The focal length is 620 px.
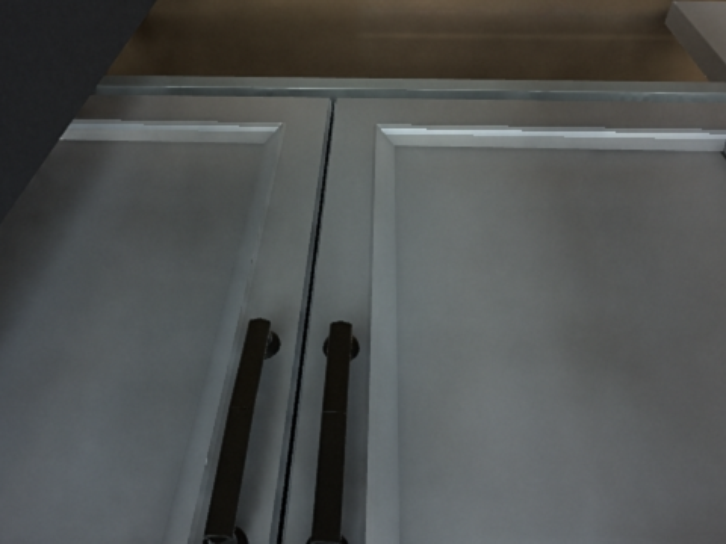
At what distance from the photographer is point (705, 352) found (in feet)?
1.006

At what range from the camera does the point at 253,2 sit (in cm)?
61.2

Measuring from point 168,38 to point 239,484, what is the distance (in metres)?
0.550

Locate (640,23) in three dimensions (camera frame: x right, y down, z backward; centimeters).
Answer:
(27.3, -24.5, -62.1)

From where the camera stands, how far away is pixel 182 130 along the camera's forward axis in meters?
0.435

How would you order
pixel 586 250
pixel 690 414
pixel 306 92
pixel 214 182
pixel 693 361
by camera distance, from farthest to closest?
pixel 306 92 > pixel 214 182 > pixel 586 250 > pixel 693 361 > pixel 690 414

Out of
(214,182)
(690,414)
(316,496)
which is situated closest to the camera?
(316,496)

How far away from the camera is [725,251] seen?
0.359 metres

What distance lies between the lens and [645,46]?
63.7 cm

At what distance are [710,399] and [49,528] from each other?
28.9cm

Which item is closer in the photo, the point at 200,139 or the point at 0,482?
the point at 0,482

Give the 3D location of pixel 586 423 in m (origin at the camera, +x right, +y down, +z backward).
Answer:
(0.098, 0.067, -0.277)

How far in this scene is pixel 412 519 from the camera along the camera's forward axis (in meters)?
0.244

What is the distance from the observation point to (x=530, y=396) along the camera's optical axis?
11.28 inches

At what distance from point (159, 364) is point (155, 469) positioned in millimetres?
55

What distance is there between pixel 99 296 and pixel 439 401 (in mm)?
188

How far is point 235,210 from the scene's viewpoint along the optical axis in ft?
1.246

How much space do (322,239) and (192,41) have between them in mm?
401

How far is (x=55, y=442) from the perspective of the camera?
26.4 centimetres

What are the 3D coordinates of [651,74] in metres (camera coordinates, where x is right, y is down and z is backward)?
(0.300, -0.206, -0.659)

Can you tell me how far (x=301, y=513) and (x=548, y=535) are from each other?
9.6cm

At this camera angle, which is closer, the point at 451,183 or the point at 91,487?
the point at 91,487

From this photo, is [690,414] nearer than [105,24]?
Yes
